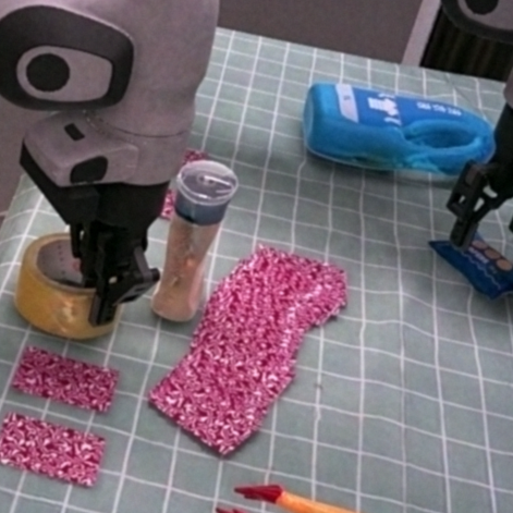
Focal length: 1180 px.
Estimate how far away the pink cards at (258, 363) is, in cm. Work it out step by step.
True size ~ 8.9 cm
Edges: (207, 334), (289, 381)
Size in the image = sqrt((289 - 207)**2 + (381 - 334)**2) = 95 px
Depth = focal length * true size / size in the image = 1180 * 8.9 / 95 = 110.5 cm
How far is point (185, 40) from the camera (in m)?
0.872
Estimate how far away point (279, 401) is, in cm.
106.4
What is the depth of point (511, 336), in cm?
119.5
